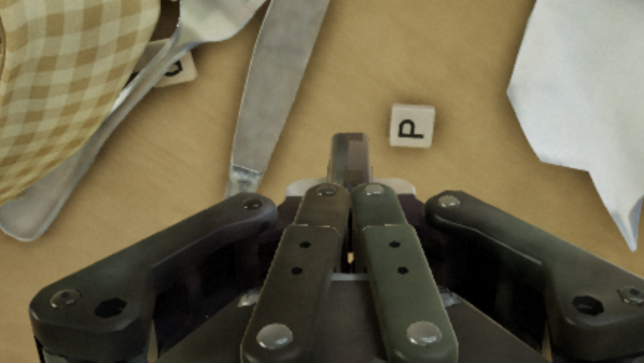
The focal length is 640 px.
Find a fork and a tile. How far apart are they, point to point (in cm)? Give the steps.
Fork: pixel (223, 12), depth ≈ 26.0 cm
Tile: pixel (417, 121), depth ≈ 27.7 cm
Difference across the image ≈ 9.2 cm
Depth difference = 27.7 − 26.0 = 1.7 cm
Straight-line distance = √(difference across the image² + depth difference²) = √(9.2² + 1.7²) = 9.4 cm
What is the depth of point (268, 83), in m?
0.269
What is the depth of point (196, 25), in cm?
26.0
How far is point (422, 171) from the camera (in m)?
0.292
